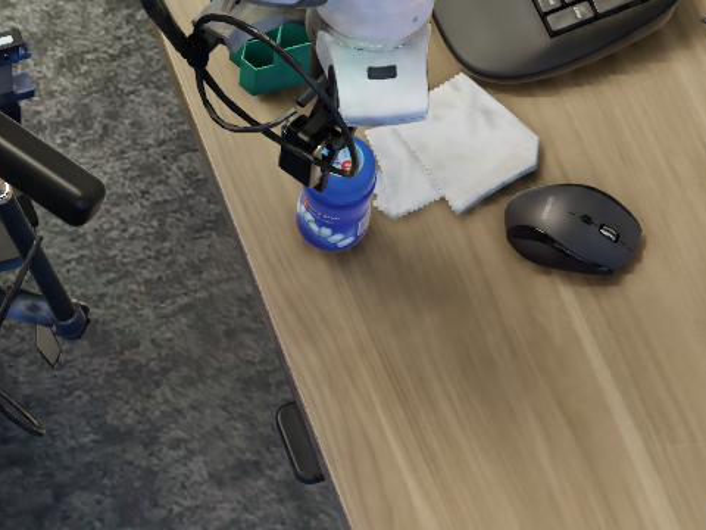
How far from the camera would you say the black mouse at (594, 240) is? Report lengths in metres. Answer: 2.5
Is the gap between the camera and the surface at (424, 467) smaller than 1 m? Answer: Nope.
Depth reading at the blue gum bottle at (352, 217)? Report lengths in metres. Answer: 2.5
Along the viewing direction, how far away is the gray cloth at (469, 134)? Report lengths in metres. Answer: 2.6
